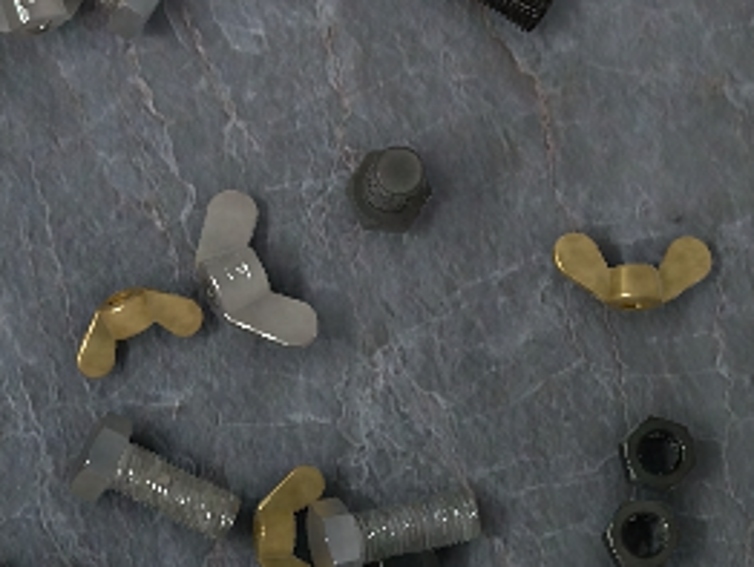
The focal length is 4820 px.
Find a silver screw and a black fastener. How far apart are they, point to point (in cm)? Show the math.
Silver screw: pixel (113, 459), depth ≈ 144.1 cm
Black fastener: pixel (660, 430), depth ≈ 146.5 cm
Difference in the image plane ≈ 16.6 cm
Depth difference = 146.5 − 144.1 = 2.4 cm
Total distance = √(difference in the image plane² + depth difference²) = √(16.6² + 2.4²) = 16.8 cm
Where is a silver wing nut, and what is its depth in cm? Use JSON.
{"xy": [294, 323], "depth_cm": 146.1}
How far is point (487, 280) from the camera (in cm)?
148.5
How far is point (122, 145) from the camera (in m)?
1.489
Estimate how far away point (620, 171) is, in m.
1.496
